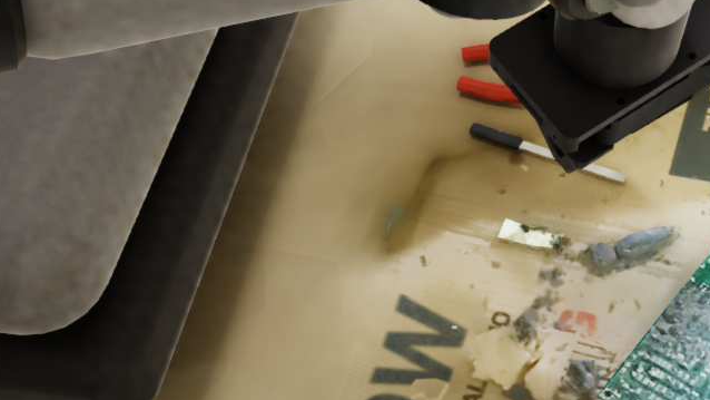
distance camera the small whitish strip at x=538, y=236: 613 mm
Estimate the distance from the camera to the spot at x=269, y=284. 632 mm
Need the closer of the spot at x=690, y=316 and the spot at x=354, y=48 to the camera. The spot at x=690, y=316
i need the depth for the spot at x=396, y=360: 580 mm
